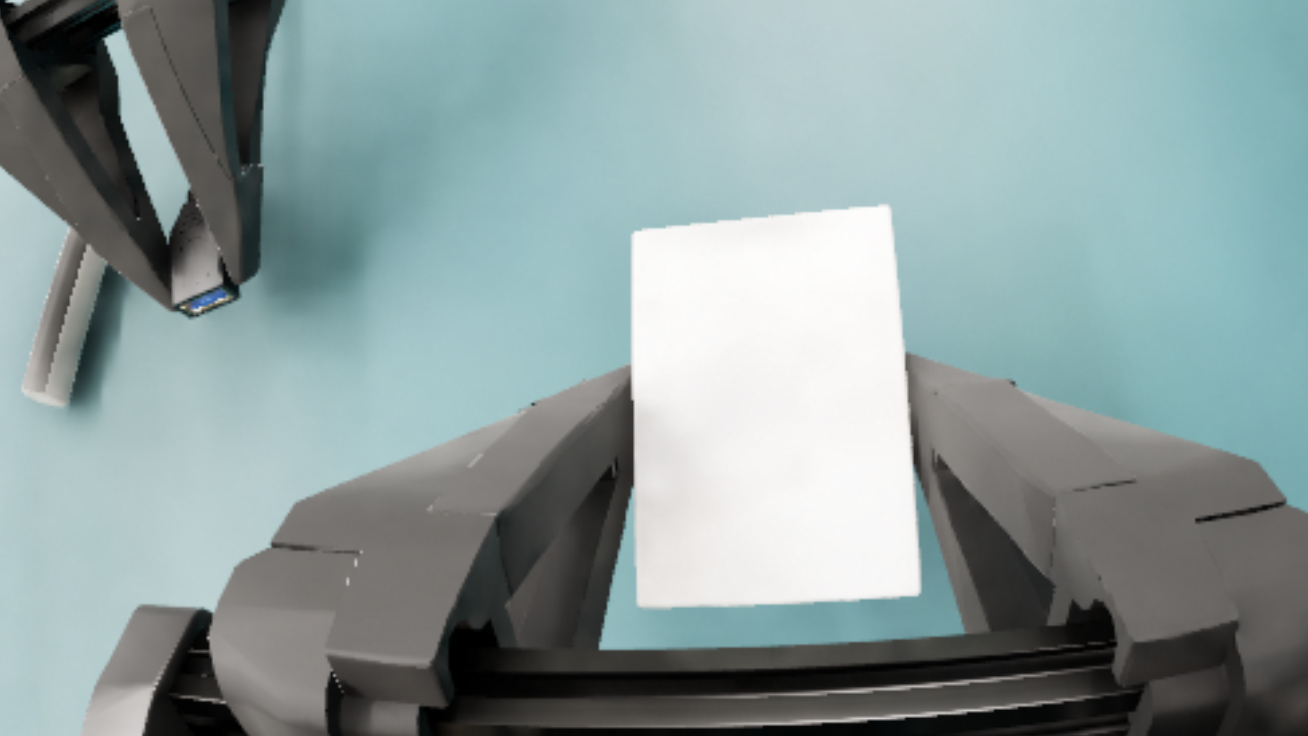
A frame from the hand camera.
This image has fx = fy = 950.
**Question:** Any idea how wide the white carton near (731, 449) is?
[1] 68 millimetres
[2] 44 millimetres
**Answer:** 2

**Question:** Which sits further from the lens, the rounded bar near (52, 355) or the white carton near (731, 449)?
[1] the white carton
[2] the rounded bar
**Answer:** 2

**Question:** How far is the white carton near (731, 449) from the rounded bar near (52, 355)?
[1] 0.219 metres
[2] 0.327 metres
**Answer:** 1

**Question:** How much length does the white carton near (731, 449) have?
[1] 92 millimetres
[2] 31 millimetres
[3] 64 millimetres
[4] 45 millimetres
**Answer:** 3

